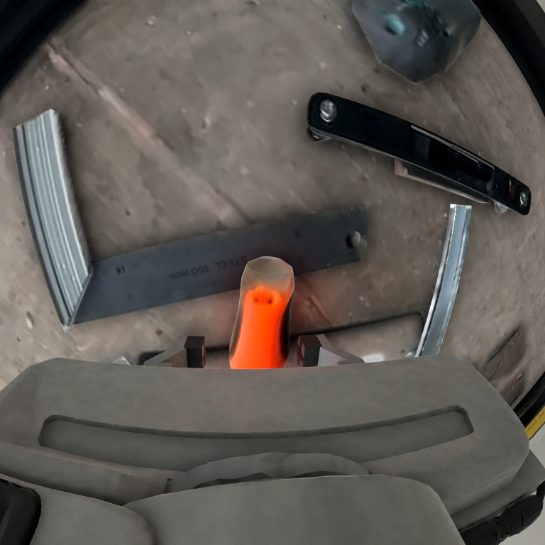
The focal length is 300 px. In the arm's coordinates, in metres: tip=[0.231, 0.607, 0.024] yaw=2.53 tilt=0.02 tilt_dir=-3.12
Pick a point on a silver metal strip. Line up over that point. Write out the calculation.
Silver metal strip: pixel (448, 285)
Going straight down, the gripper lands at: (250, 337)
Gap right in the image ~ 0.139 m
Gap up in the image ~ 0.032 m
Image right, in the arm's axes = (cos(yaw), sin(yaw)) = (cos(2.53), sin(2.53)) = (-0.819, 0.574)
Image up, in the arm's axes = (-sin(yaw), cos(yaw)) = (-0.574, -0.819)
Move = gap right * image right + gap up * image up = 0.139 * (-0.819, 0.574) + 0.032 * (-0.574, -0.819) = (-0.132, 0.054) m
Goal = tip + move = (0.231, 0.607) + (-0.132, 0.054) = (0.099, 0.661) m
Distance to move = sqrt((-0.132)**2 + 0.054**2) = 0.143 m
Lined up before moving (within 0.02 m)? 0.143 >= 0.02, so no
